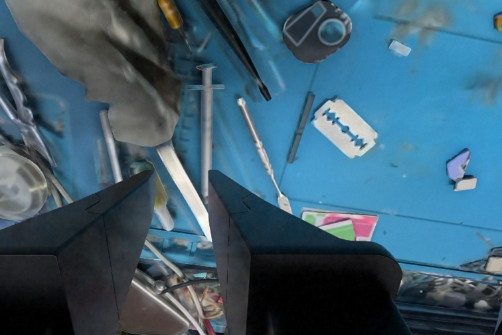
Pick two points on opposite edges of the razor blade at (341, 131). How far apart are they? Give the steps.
Actual size ≈ 2.2 cm
Endpoints: (332, 142), (358, 115)
Size in pixels = √((358 - 332)² + (142 - 115)²) = 37 px
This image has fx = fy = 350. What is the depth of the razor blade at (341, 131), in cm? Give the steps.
Depth = focal length × actual size / size in pixels = 350 × 2.2 / 37 = 20.8 cm
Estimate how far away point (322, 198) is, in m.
0.23
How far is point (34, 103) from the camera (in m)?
0.20
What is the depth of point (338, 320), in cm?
6.1
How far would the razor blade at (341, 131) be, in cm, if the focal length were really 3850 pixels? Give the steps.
Depth = focal length × actual size / size in pixels = 3850 × 2.2 / 37 = 228.9 cm
